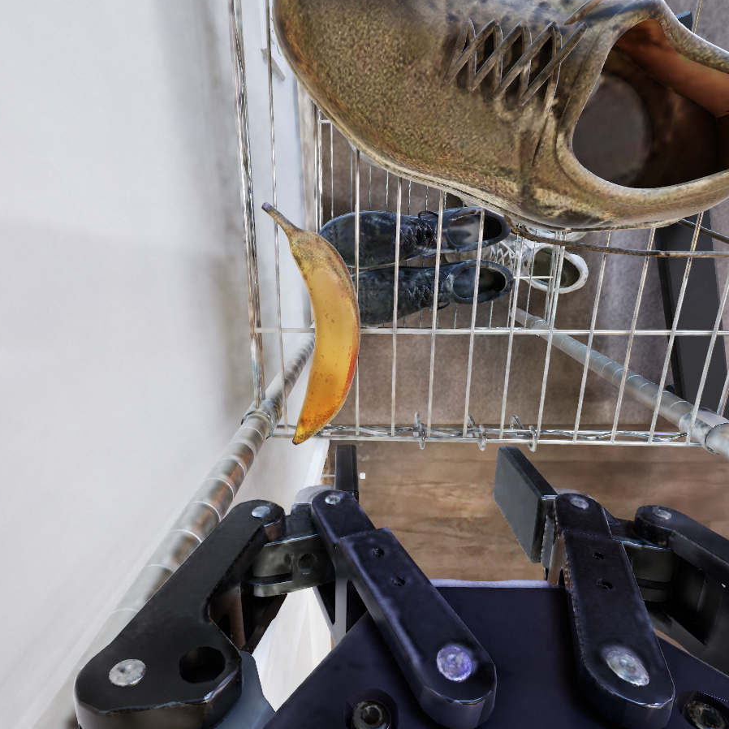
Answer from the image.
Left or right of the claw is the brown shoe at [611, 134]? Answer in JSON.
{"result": "right"}
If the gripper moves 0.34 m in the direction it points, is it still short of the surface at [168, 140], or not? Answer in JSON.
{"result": false}
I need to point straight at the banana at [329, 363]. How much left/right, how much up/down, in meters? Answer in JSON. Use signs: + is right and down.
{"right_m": -0.042, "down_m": -0.004}
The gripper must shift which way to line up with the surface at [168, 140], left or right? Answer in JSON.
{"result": "left"}
